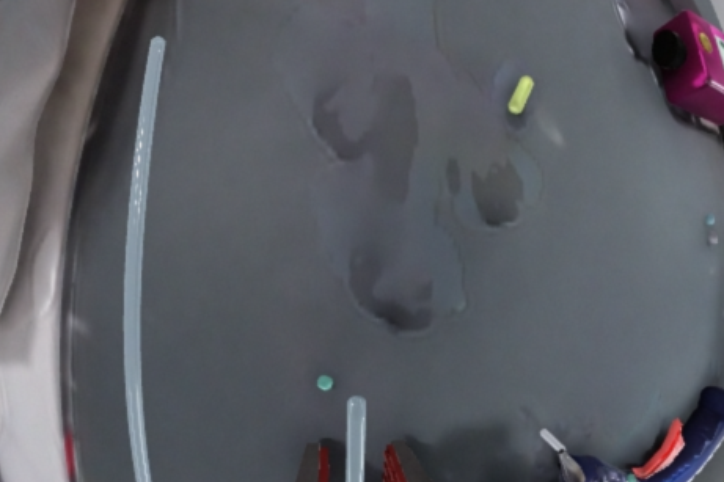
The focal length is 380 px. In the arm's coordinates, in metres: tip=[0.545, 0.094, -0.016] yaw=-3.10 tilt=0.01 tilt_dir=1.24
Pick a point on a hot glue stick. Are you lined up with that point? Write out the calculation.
Hot glue stick: pixel (354, 408)
Spot straight below the gripper: (354, 460)
Offset right in the image ≈ 0.000 m
Offset up in the image ≈ 0.023 m
Image right, in the arm's axes = (cos(yaw), sin(yaw)) = (cos(-3.10), sin(-3.10)) = (-0.999, -0.042)
Image up, in the arm's axes = (-sin(yaw), cos(yaw)) = (0.042, -0.999)
Move = offset right × image right + offset up × image up = 0.000 × (-0.999, -0.042) + 0.023 × (0.042, -0.999) = (0.001, -0.023) m
Target = tip + move = (0.545, 0.094) + (0.001, -0.023) = (0.546, 0.071) m
Length of the move = √(0.001² + (-0.023)²) = 0.023 m
Lined up (within 0.02 m)? 0.023 ≥ 0.02, so no
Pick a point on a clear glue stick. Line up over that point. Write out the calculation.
Clear glue stick: pixel (148, 90)
Spot straight below the gripper: (354, 460)
Offset right in the image ≈ -0.084 m
Offset up in the image ≈ 0.147 m
Image right, in the arm's axes = (cos(yaw), sin(yaw)) = (cos(-3.10), sin(-3.10)) = (-0.999, -0.042)
Image up, in the arm's axes = (-sin(yaw), cos(yaw)) = (0.042, -0.999)
Move = offset right × image right + offset up × image up = -0.084 × (-0.999, -0.042) + 0.147 × (0.042, -0.999) = (0.090, -0.143) m
Target = tip + move = (0.545, 0.094) + (0.090, -0.143) = (0.635, -0.049) m
Length of the move = √(0.090² + (-0.143)²) = 0.169 m
Lined up before the move (within 0.02 m)? 0.169 ≥ 0.02, so no
